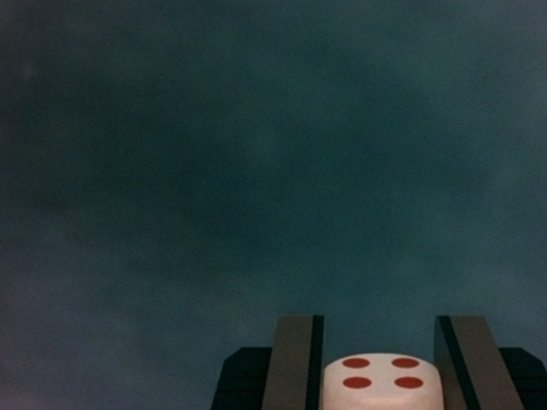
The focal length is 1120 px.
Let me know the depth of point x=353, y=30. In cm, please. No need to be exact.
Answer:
21 cm
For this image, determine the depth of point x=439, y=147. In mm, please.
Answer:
212 mm
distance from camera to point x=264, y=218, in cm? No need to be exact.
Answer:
22 cm
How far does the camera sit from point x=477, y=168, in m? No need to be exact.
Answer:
0.21 m
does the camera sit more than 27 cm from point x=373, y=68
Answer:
no
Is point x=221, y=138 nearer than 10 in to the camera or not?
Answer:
yes
